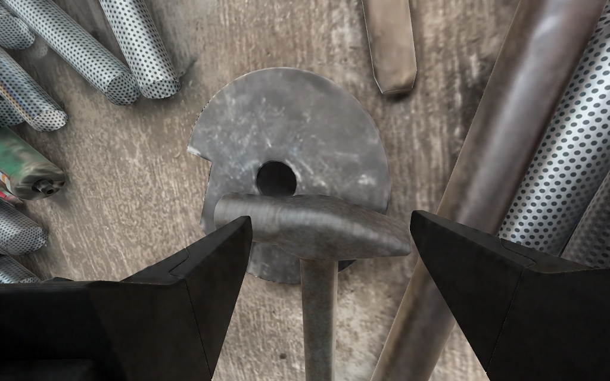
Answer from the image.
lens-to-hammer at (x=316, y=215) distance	15.8 centimetres
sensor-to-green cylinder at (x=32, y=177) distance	32.4 centimetres
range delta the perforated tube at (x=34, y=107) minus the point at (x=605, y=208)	13.7 centimetres
